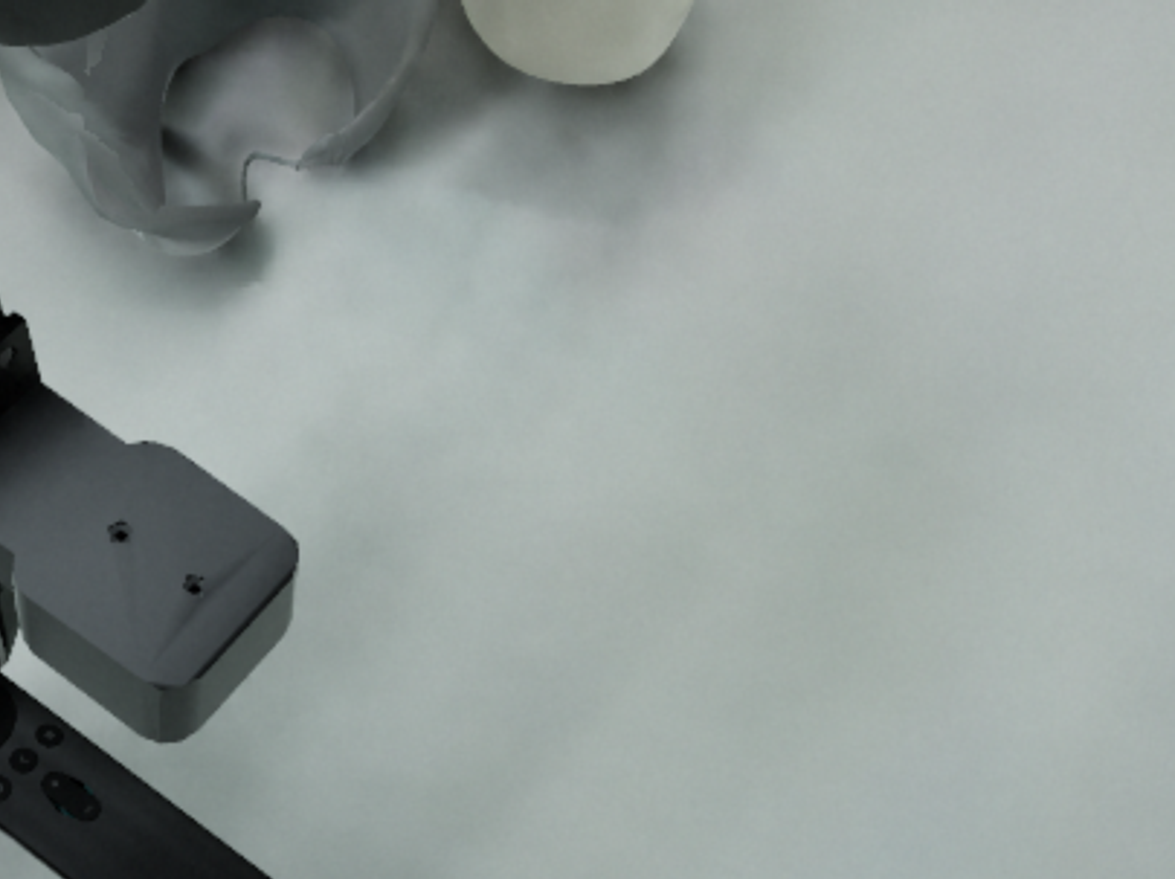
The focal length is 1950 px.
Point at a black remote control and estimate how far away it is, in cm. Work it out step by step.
Position in the image: (105, 816)
Edges: (21, 846), (98, 747)
Span in pixels = √((98 - 21)² + (846 - 747)²) = 125 px
True span ≈ 3.6 cm
Distance = focal length × true span / span in pixels = 1950 × 3.6 / 125 = 56.2 cm
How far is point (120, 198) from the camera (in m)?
0.690
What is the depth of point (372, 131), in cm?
76.0
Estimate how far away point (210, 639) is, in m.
0.402
